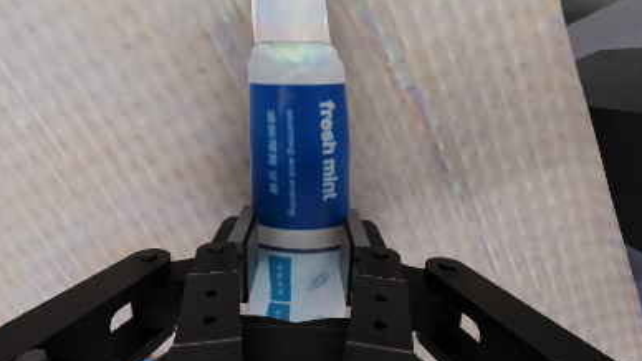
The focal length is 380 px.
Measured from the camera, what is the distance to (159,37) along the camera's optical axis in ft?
0.514

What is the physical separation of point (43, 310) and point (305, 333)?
58mm

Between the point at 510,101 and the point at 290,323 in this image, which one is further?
the point at 510,101

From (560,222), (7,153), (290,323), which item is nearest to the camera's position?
(290,323)

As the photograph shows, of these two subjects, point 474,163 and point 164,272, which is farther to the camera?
point 474,163

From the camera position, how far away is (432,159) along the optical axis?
17.9 centimetres

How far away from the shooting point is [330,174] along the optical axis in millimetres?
131

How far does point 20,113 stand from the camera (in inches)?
6.38

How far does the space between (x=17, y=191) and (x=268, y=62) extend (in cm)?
14.7

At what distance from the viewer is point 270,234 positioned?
5.55 inches

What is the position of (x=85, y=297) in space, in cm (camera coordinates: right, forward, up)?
(-5.5, 8.6, -2.7)

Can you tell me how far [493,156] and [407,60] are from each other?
0.201 feet

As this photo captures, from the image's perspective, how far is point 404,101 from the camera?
0.561ft

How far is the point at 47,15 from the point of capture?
152mm

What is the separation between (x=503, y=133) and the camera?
0.178m

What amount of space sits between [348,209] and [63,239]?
14.3 centimetres

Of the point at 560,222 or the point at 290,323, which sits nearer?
the point at 290,323

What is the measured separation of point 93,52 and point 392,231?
15.9cm

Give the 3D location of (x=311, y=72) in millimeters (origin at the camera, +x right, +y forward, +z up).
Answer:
(-3, 114, 33)

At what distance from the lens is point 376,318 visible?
77mm

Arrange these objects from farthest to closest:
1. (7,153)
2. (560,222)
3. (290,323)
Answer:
(560,222) > (7,153) > (290,323)

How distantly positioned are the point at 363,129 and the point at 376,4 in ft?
0.174

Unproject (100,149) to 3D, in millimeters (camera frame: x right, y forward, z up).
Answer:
(-102, 169, 14)
